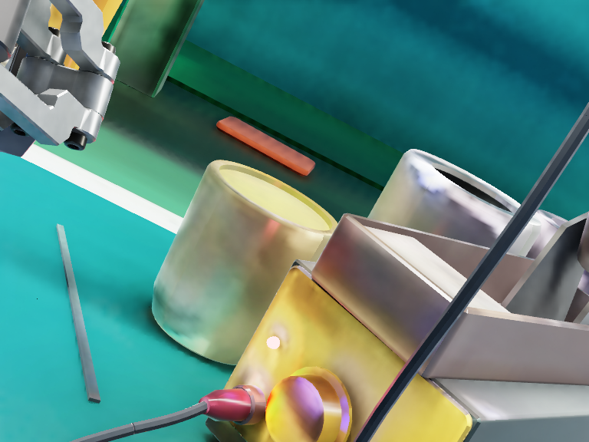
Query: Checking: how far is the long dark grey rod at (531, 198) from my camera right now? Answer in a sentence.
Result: It's about 281 mm away.
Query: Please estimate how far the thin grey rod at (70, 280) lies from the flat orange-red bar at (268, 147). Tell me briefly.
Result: Looks like 574 mm.
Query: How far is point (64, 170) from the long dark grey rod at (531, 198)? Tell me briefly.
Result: Roughly 455 mm in a straight line.
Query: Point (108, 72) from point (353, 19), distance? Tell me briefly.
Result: Just about 1312 mm.
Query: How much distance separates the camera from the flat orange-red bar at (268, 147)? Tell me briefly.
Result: About 1068 mm from the camera.
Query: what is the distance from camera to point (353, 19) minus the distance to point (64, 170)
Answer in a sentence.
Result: Point (353, 19) is 840 mm farther back.
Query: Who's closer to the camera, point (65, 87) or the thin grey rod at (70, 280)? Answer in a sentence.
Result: Point (65, 87) is closer.
